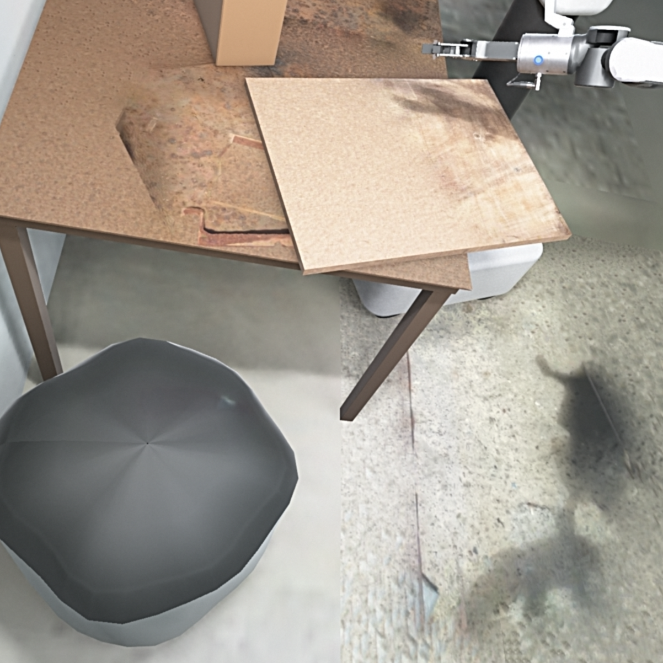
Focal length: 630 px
The real-world distance between the large plain wood panel at pixel (x=449, y=197) and the dark grey rounded form at pixel (x=60, y=504) is approximately 81.3 cm.
Of the dark grey rounded form at pixel (x=60, y=504) and the surface at (x=228, y=302), nearest the camera position is the dark grey rounded form at pixel (x=60, y=504).
The 3D distance between the surface at (x=201, y=538) and the surface at (x=415, y=474) comes to 83.5 cm.
Straight-line distance, the surface at (x=313, y=233) to the surface at (x=209, y=499): 44.7 cm.
The distance from the camera to the large plain wood panel at pixel (x=449, y=197) is 115.5 cm.
The vector from the surface at (x=228, y=302) to the surface at (x=182, y=87) has a length of 72.6 cm.
Depth-wise, of the surface at (x=209, y=499) and the surface at (x=417, y=491), the nearer is the surface at (x=209, y=499).
